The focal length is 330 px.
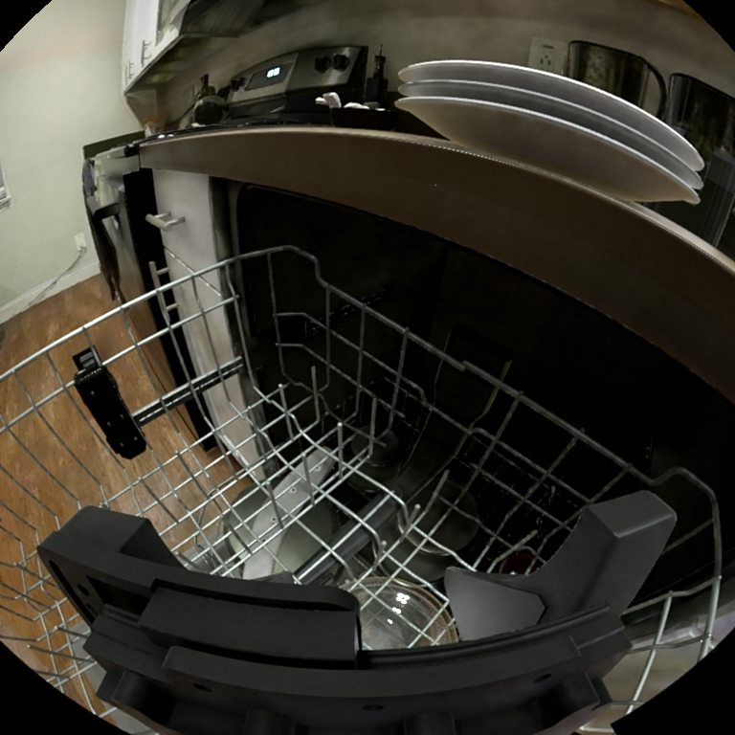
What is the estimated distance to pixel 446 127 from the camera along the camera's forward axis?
5.62 inches

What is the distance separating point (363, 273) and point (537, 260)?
0.464m

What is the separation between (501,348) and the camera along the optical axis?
268 millimetres

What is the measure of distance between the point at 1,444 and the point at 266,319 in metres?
1.568

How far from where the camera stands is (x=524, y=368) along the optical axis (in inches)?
29.42

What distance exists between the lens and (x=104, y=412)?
273 millimetres

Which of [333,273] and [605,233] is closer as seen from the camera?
[605,233]

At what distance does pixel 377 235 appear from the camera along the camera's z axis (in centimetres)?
53.1

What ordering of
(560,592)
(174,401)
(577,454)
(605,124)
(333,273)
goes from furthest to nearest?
(577,454) > (333,273) > (174,401) > (605,124) > (560,592)

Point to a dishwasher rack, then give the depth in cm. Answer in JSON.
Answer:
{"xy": [463, 381], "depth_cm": 29.4}

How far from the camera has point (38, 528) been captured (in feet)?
2.073

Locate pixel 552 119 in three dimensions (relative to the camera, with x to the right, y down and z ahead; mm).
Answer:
(69, -92, 86)

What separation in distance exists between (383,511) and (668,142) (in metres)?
0.356

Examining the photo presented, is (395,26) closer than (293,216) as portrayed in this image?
No

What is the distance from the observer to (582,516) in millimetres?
50

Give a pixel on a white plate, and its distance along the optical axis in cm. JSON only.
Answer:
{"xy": [454, 115], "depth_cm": 12.1}

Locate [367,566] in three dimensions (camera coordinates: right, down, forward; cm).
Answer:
(0.1, 40.3, 59.6)

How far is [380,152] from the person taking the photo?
13.7 cm

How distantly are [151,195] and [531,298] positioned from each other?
800mm
